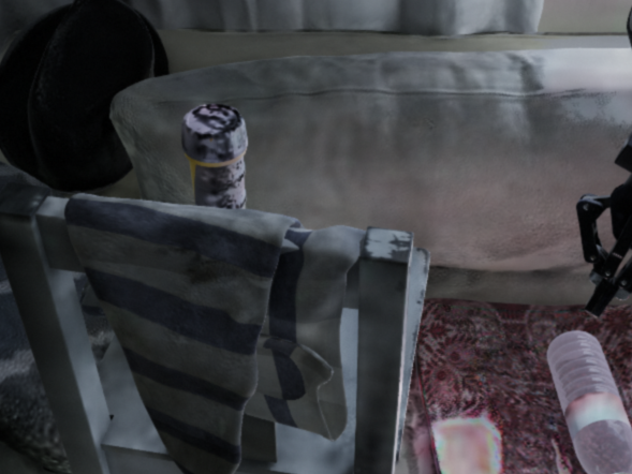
What distance is the plastic bottle located at column 603, row 413 from the camera at?

35.1 inches.

whats closer to the camera the grey striped towel located at column 178, row 279 or pixel column 465, row 225

The grey striped towel located at column 178, row 279.

Of the flashlight located at column 226, row 192 and pixel column 176, row 395, which is a longer way from the camera?

The flashlight located at column 226, row 192.

Find the distance between pixel column 26, row 40 and the camera.

45.5 inches.

